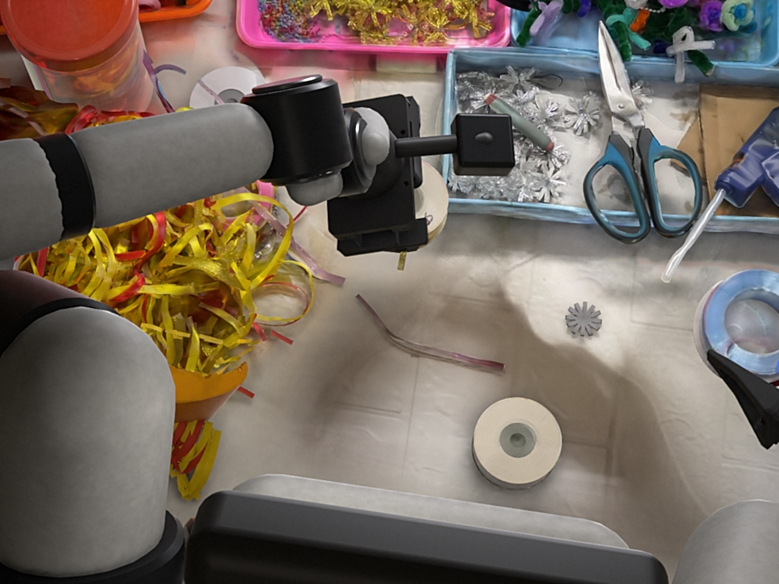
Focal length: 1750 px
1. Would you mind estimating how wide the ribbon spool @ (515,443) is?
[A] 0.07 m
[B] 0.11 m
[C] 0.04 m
A
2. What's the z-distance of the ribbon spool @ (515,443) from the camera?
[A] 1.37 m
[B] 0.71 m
A
